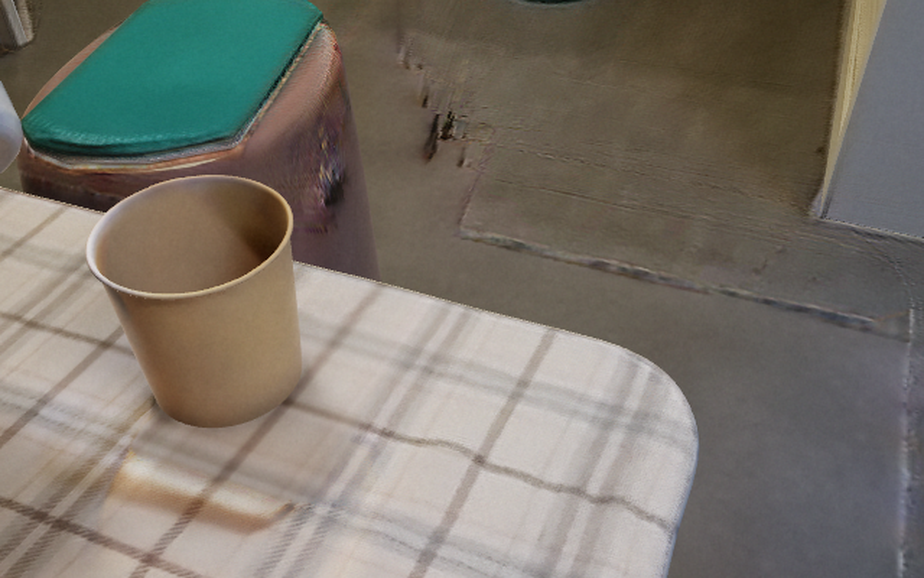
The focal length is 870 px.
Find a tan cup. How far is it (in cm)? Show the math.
Pixel: (228, 343)
Edges: (161, 182), (275, 407)
Size in pixels = √((275 − 161)² + (407 − 182)²) = 252 px
Actual size ≈ 11.8 cm
Distance = focal length × actual size ÷ size in pixels = 870 × 11.8 ÷ 252 = 40.7 cm
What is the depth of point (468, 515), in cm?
36.9
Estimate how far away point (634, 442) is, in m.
0.397
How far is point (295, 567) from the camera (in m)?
0.351
